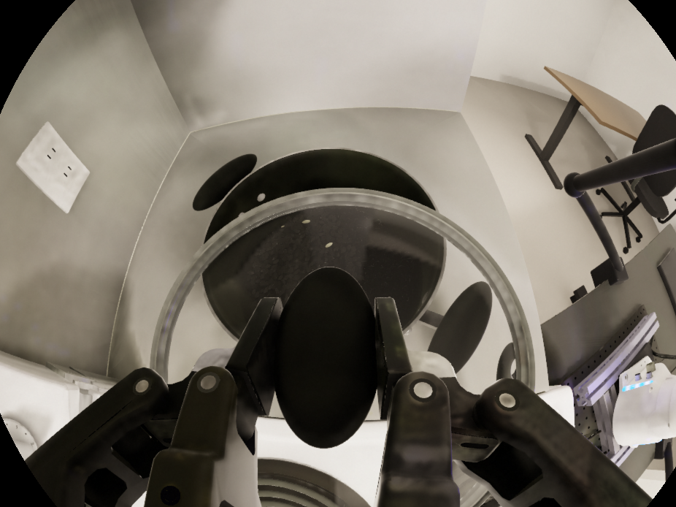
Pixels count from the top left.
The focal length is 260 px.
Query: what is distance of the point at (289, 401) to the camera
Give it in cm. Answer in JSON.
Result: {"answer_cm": 7.1}
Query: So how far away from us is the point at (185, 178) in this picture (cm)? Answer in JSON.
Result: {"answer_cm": 44.5}
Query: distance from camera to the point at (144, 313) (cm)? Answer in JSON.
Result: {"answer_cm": 31.7}
